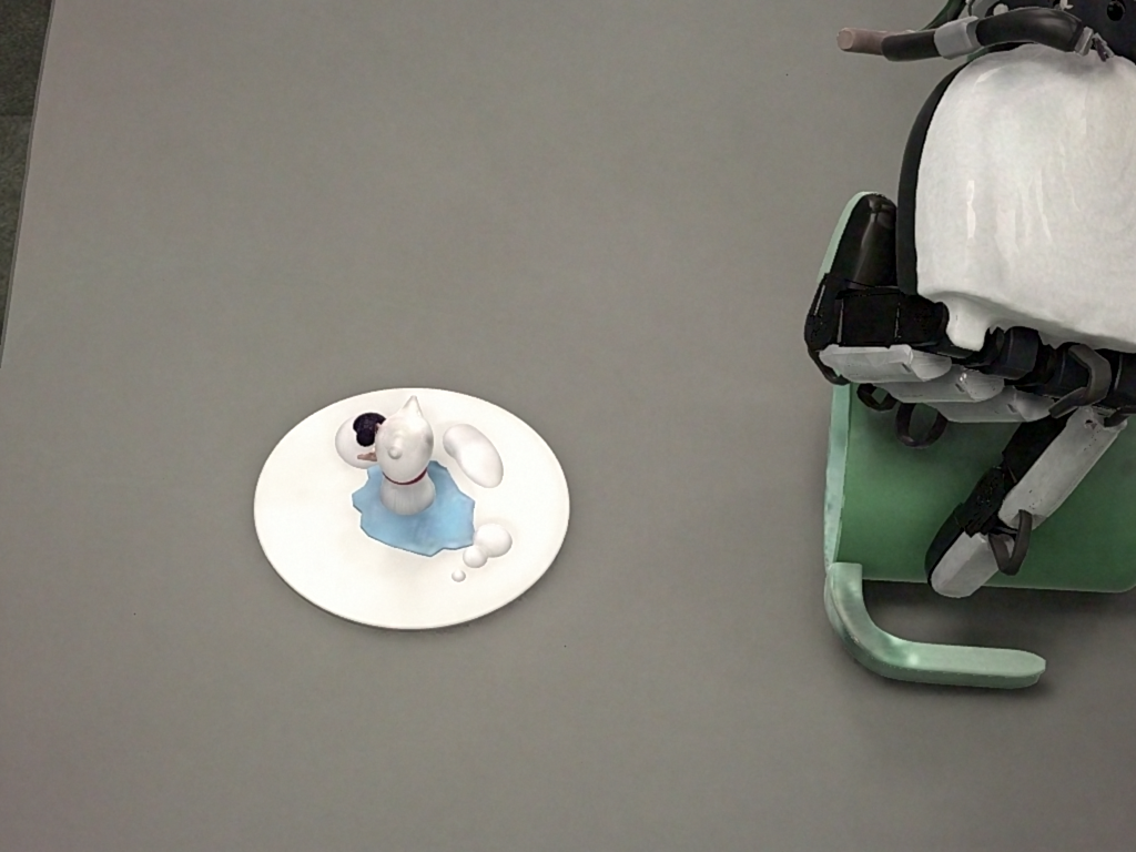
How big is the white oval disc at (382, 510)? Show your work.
True span ~ 10.7 cm
Opposite edges: (254, 510), (569, 510)
Span in the image = 569 - 254 = 315 px
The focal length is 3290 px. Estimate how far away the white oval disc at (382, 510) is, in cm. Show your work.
Depth = focal length * true span / span in the image = 3290 * 10.7 / 315 = 111.8 cm
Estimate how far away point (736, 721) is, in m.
1.064
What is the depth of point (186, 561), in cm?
110.3
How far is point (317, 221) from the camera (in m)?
1.216
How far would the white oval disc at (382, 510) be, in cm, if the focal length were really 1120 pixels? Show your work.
Depth = focal length * true span / span in the image = 1120 * 10.7 / 315 = 38.0 cm
